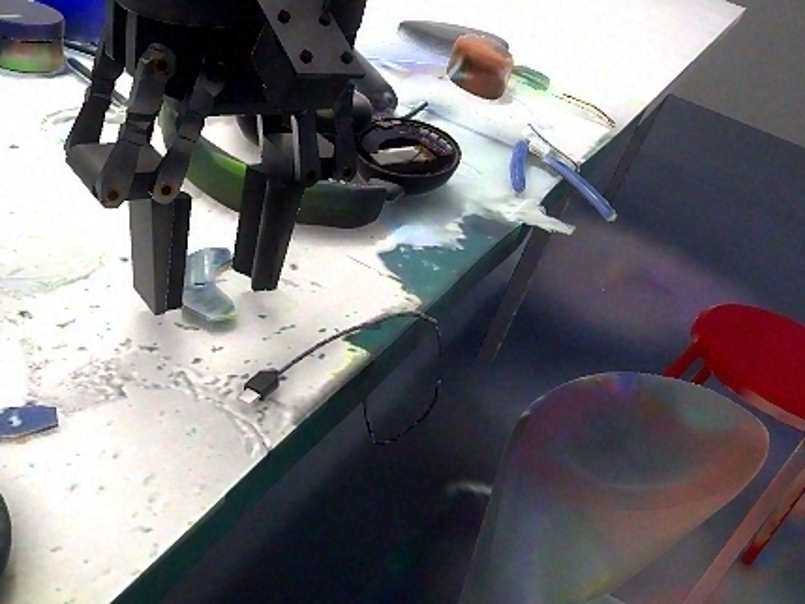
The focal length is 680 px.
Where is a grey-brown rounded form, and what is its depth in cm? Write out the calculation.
Pixel: (638, 451)
Edge pixels: (465, 580), (710, 390)
Apparent size = √((710 − 465)² + (580 − 390)²) = 310 px
True size ≈ 44.9 cm
Distance = focal length × true size / apparent size = 680 × 44.9 / 310 = 98.5 cm
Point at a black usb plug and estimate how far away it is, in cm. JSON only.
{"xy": [263, 389], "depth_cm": 28.0}
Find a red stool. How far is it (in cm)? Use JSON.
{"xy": [772, 342], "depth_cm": 107.9}
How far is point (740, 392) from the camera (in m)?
0.98
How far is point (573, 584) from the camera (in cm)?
90.1
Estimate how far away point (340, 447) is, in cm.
131.6
